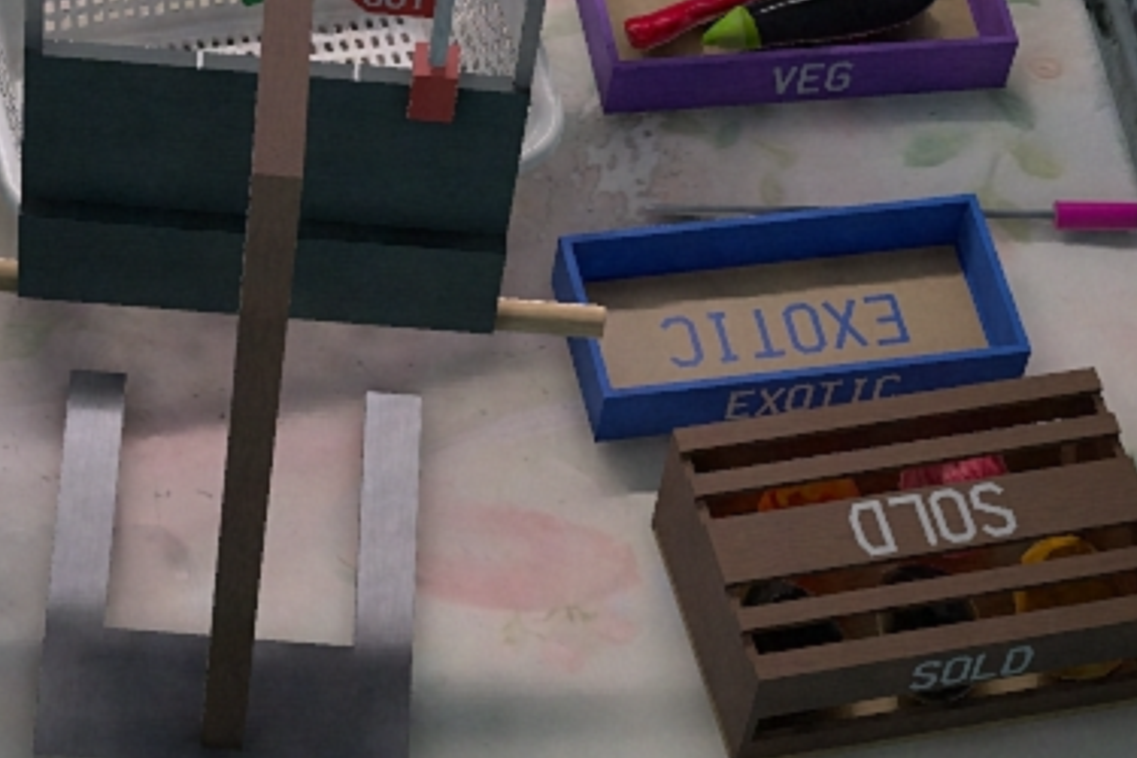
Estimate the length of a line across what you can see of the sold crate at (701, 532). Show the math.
Physical size ≈ 20.1 cm
Edge pixels: (896, 397), (952, 736)
Size in pixels = √((952 − 896)² + (736 − 397)²) = 344 px
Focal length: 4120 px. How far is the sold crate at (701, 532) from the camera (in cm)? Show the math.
Depth = focal length × physical size / size in pixels = 4120 × 20.1 / 344 = 240.7 cm
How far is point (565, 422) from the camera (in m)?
2.521
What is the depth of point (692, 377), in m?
2.537
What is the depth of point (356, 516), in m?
2.469
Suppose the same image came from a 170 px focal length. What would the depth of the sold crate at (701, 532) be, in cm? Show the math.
Depth = focal length × physical size / size in pixels = 170 × 20.1 / 344 = 9.9 cm
